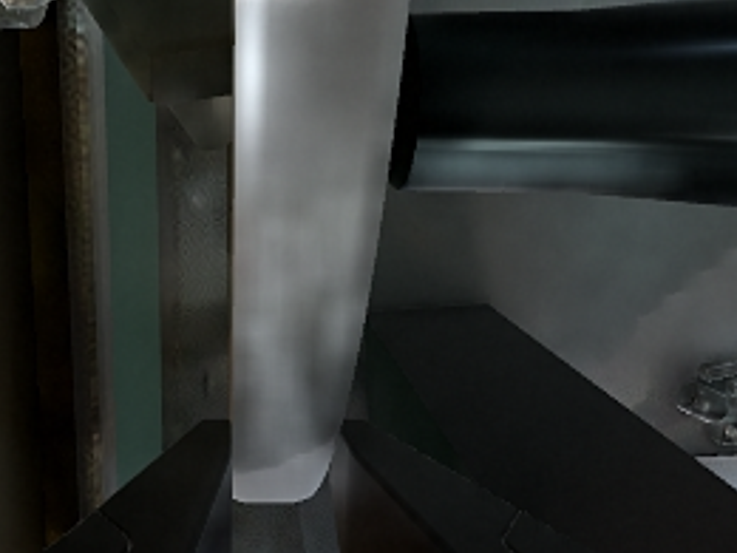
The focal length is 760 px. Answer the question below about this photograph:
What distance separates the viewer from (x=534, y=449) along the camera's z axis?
0.539m

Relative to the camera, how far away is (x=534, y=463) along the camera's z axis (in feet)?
1.703

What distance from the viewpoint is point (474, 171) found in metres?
0.082

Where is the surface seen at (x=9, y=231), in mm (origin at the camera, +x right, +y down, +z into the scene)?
(-143, -18, 280)

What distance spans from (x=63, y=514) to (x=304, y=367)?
0.309 metres

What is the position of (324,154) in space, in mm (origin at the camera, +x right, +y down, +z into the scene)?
(-4, -11, 66)

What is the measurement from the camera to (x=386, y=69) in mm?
63

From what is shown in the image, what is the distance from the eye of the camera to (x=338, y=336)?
3.19 inches

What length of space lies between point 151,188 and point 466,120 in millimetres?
706

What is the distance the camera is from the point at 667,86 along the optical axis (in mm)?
80

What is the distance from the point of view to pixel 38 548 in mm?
326

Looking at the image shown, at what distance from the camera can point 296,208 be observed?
0.069m
